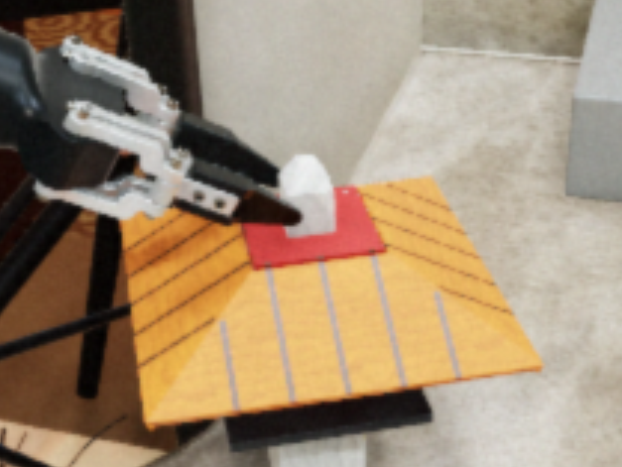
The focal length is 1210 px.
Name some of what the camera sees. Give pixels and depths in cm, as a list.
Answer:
- tier (364,266): 54.5 cm

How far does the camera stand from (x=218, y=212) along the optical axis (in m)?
0.52

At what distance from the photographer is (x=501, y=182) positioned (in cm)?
94.0

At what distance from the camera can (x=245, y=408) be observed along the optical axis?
508mm

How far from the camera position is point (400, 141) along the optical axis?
100.3cm

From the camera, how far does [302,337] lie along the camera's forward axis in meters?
0.53

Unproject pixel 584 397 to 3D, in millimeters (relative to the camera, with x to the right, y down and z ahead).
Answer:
(161, 96, 722)

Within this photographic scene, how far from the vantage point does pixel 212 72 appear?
125.6 centimetres

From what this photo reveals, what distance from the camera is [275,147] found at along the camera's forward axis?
1.28 metres

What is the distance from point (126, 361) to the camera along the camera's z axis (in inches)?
81.26

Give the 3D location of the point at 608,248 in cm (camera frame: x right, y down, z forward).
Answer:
(20.8, 1.0, 85.7)
